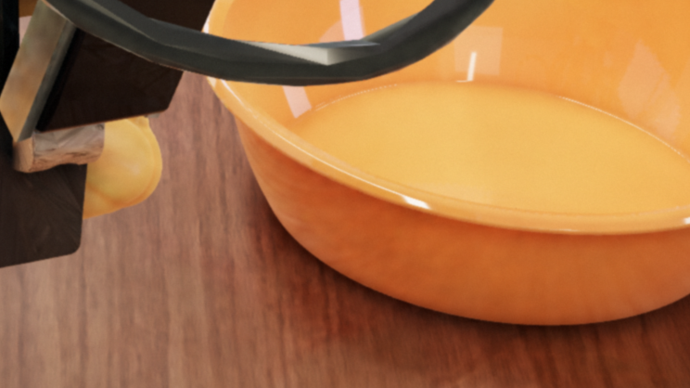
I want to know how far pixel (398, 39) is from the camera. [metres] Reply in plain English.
Around 0.369 m.
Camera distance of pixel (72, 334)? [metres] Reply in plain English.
I'd estimate 0.659 m.
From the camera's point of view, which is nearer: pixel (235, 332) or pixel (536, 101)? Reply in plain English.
Pixel (235, 332) is the nearer one.
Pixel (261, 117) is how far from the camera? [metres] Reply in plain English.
The depth is 0.669 m.
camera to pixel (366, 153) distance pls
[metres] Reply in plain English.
The camera is 0.744 m from pixel (366, 153).
